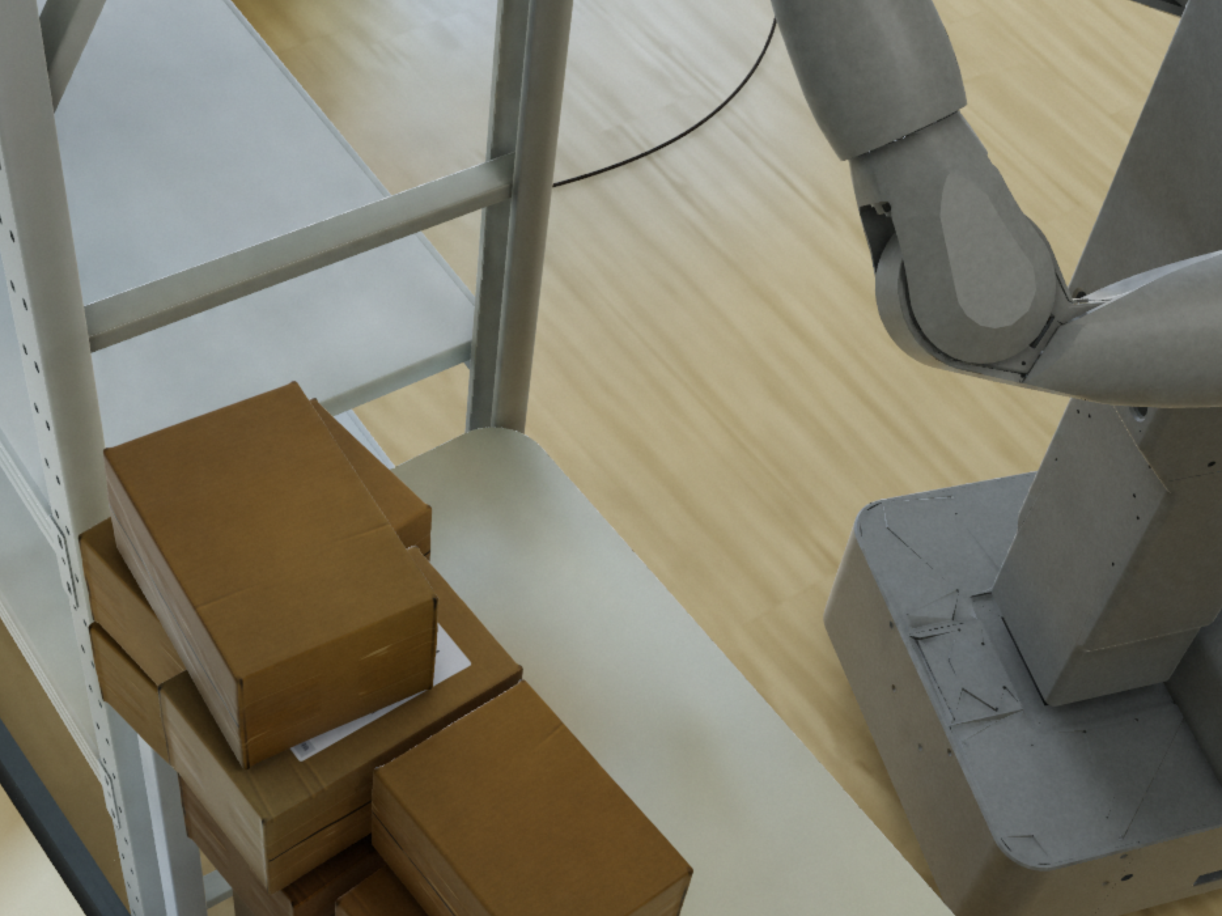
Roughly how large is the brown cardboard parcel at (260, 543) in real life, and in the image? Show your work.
Physical span ≈ 21.6 cm
Opposite edges: (189, 418), (360, 718)
Span in the image = √((360 − 189)² + (718 − 418)²) = 345 px
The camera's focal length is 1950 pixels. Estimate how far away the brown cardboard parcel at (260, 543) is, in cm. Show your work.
Distance = focal length × physical span ÷ span in the image = 1950 × 21.6 ÷ 345 = 122.1 cm
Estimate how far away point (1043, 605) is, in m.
2.081
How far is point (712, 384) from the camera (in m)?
2.702
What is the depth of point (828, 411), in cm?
270.4
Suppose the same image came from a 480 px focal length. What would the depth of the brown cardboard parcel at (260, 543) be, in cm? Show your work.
Distance = focal length × physical span ÷ span in the image = 480 × 21.6 ÷ 345 = 30.1 cm
